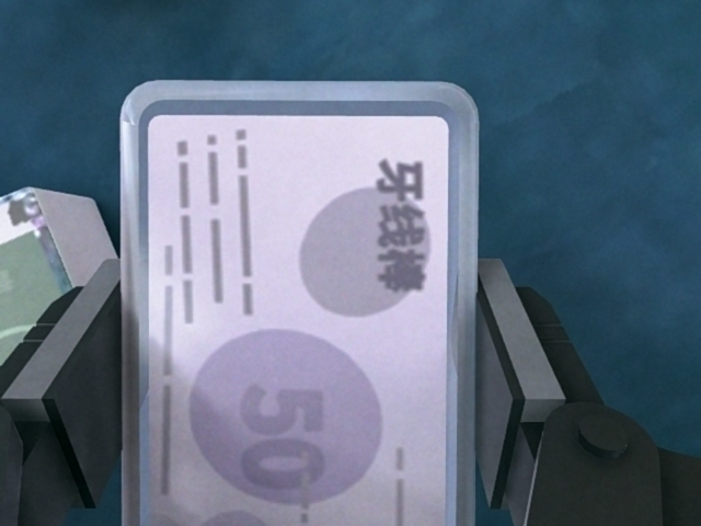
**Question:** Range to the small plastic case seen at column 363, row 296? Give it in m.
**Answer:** Looks like 0.087 m.

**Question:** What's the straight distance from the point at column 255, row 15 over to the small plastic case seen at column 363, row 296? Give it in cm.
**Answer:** That's roughly 15.9 cm.

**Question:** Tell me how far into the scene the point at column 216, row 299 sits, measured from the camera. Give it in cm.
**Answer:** I'd estimate 8.7 cm.

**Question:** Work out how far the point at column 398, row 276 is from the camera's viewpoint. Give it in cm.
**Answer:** About 8.7 cm from the camera.

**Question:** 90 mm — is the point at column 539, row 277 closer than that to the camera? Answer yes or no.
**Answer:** No

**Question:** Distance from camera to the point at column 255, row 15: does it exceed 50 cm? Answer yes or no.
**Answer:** No

